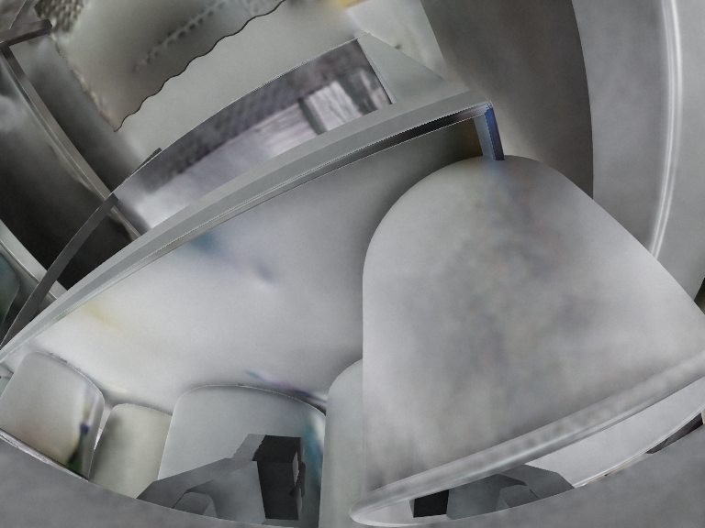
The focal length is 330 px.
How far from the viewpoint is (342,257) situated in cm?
14.4

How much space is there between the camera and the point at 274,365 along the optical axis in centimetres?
20.6

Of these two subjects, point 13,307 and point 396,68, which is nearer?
point 396,68

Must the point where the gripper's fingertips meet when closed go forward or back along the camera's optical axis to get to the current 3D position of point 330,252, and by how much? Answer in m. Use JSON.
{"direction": "forward", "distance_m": 0.061}

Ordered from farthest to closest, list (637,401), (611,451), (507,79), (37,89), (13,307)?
(37,89) > (13,307) > (507,79) > (611,451) > (637,401)

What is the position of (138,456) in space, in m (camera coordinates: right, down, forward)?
(-0.200, 0.180, 0.226)

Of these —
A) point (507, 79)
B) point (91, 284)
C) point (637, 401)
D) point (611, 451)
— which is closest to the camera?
point (637, 401)

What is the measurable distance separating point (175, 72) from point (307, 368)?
874 millimetres

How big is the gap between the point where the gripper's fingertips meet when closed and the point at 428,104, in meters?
0.111

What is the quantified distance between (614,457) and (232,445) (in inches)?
8.40

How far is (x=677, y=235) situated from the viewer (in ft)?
0.365

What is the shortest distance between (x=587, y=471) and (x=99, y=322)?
28.9 centimetres

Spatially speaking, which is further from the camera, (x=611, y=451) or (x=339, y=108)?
(x=339, y=108)

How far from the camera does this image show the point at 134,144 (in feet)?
2.694

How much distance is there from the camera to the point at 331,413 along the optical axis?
18.4 cm

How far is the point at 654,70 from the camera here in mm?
71

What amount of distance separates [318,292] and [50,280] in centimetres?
61.3

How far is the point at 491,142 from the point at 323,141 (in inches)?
2.33

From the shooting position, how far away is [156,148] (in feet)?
2.762

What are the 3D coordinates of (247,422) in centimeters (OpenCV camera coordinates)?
(-7.2, 10.8, 20.0)

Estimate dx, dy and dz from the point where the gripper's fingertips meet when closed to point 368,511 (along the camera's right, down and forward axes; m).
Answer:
(0.003, -0.003, -0.027)

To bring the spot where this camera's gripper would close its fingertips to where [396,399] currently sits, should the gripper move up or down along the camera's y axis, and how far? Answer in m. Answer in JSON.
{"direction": "up", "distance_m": 0.025}

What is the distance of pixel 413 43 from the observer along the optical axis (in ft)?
2.256

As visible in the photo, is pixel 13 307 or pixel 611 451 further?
pixel 13 307

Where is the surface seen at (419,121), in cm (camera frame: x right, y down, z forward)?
(2.0, -4.3, 9.3)

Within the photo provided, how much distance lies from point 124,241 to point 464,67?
36.06 inches

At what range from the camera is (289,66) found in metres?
0.722
